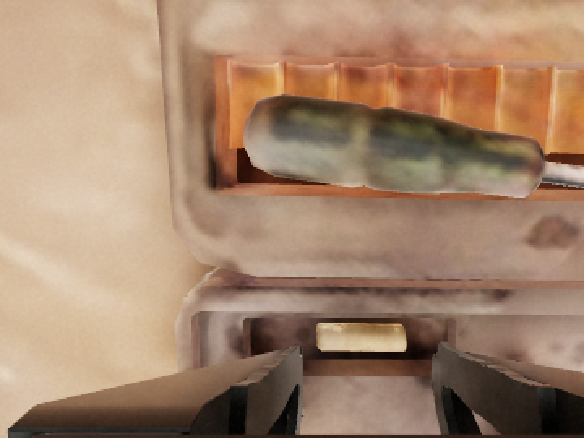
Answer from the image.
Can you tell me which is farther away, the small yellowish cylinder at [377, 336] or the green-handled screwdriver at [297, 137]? the small yellowish cylinder
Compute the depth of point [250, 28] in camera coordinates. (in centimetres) 10.4 centimetres
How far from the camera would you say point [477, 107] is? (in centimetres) 11.5 centimetres
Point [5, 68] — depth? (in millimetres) 142 millimetres
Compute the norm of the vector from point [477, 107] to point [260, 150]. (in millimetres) 61 millimetres
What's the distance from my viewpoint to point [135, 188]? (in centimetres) 14.5 centimetres
